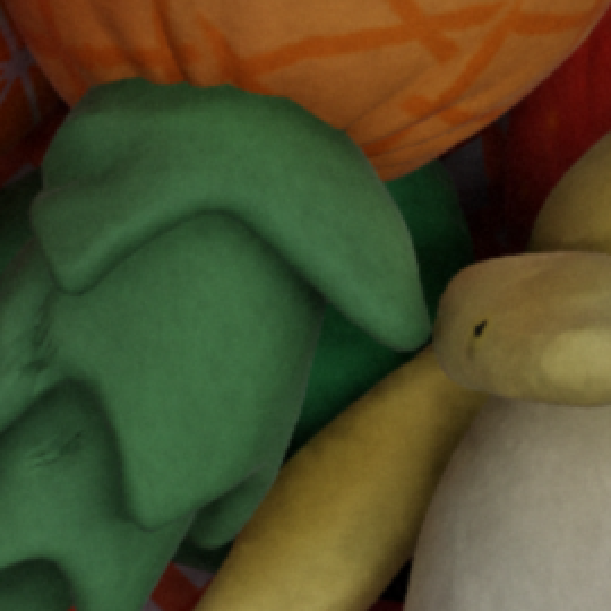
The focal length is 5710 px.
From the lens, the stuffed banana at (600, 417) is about sixty-seven centimetres away.
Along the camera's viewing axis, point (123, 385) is sixty-six centimetres out.
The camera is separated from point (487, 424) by sixty-eight centimetres.
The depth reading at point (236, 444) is sixty-six centimetres.
